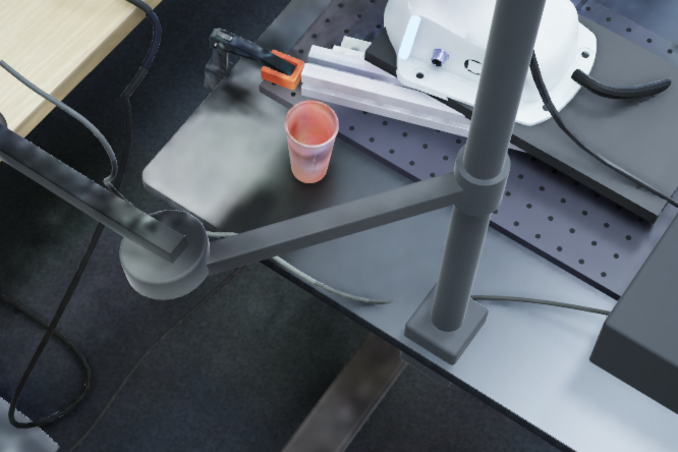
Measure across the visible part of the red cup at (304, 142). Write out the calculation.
True size: about 4.6 cm
Endpoints: (288, 142), (333, 142)
Apparent size = 333 - 288 = 45 px
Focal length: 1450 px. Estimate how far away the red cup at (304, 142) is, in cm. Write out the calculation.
Depth = focal length * true size / apparent size = 1450 * 4.6 / 45 = 148.2 cm
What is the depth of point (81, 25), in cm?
149.7
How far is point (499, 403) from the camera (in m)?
1.407
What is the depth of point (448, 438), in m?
2.160
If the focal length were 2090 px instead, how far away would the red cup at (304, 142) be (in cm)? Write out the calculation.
Depth = focal length * true size / apparent size = 2090 * 4.6 / 45 = 213.6 cm
